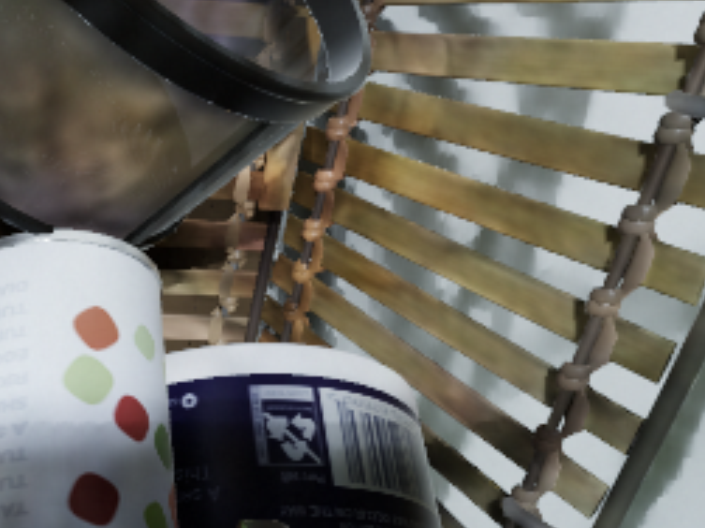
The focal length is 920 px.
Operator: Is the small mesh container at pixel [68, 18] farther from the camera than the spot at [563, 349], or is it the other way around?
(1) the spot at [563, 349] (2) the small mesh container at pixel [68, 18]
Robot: (1)
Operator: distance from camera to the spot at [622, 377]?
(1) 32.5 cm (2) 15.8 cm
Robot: (1)
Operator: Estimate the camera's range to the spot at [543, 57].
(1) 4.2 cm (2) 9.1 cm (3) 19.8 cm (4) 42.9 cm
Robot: (3)
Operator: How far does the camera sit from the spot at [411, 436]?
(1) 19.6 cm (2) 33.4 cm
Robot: (1)
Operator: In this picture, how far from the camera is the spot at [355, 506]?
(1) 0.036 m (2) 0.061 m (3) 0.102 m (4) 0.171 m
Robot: (4)
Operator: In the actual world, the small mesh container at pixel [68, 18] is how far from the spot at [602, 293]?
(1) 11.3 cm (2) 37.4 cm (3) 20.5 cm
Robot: (1)
